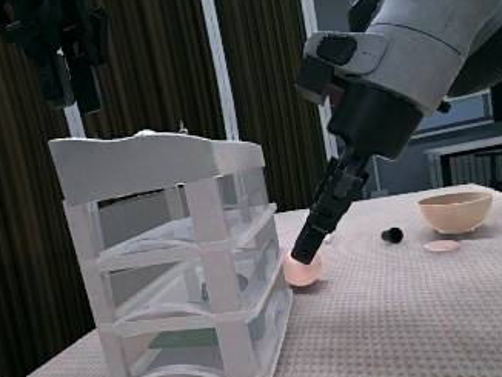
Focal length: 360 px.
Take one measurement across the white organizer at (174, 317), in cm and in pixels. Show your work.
Actual span ≈ 21.5 cm
Opposite edges: (83, 276), (278, 240)
Apparent span = √((278 − 83)² + (276 − 240)²) = 198 px
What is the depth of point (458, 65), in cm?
29.2
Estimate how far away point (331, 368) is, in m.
0.312
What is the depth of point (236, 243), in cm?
28.5
